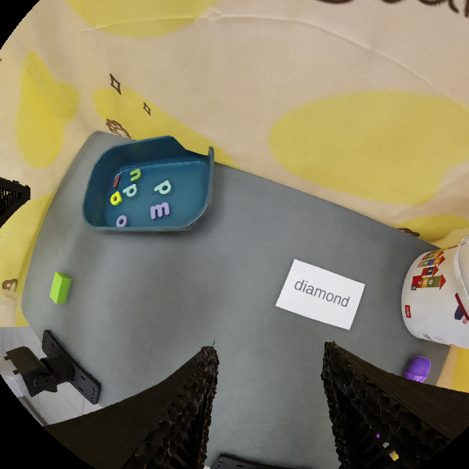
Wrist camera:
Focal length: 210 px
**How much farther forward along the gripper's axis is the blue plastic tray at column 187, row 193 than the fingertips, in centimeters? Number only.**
29.2

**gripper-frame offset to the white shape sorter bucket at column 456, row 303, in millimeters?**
252 to the right, 65 down, 77 forward

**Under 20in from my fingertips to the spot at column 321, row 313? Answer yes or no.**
yes

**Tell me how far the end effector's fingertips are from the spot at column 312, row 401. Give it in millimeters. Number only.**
313

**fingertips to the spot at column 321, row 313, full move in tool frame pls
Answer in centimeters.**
9.6 to the right, 12.3 down, 20.0 forward

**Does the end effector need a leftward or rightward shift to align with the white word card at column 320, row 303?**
right

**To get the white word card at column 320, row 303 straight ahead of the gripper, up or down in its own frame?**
down

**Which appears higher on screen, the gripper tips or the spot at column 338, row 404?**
the gripper tips

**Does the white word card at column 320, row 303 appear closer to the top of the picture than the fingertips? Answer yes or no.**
yes

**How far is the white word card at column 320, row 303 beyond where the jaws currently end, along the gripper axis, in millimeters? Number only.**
208

